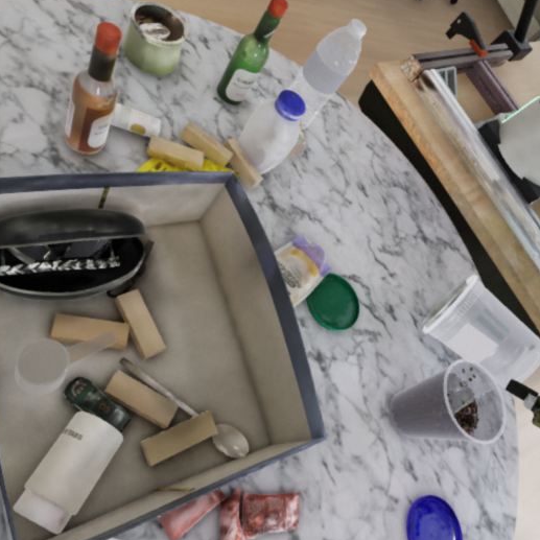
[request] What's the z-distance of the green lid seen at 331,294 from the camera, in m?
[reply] Roughly 0.687 m.
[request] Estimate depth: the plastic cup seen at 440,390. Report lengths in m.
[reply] Roughly 0.562 m.
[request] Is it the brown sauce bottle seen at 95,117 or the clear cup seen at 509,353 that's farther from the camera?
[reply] The clear cup.
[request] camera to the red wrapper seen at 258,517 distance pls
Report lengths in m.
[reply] Roughly 0.511 m.
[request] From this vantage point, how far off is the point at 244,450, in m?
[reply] Roughly 0.526 m.
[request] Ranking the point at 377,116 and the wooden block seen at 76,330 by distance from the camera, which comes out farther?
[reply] The point at 377,116.
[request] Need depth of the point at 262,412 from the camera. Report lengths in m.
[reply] Roughly 0.566 m.
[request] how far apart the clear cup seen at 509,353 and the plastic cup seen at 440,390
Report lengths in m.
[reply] Roughly 0.156 m.
